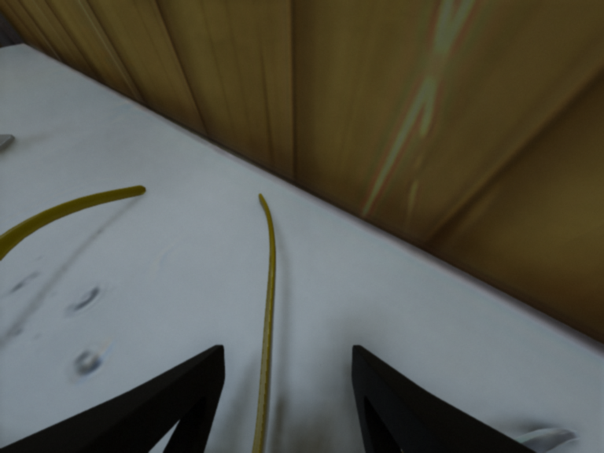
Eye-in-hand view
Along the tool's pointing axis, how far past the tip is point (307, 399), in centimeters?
Roughly 1.6 centimetres.

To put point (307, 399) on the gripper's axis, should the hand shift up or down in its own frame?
Shift down.

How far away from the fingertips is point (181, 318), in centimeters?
Point (181, 318) is 7.4 centimetres away.

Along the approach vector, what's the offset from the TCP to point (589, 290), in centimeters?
Roughly 3.1 centimetres ahead of the tips.

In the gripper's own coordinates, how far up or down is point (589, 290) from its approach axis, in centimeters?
Shift 1.3 centimetres up.

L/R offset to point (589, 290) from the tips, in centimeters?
Estimate: 14.9 centimetres right.

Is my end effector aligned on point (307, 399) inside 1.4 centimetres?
No

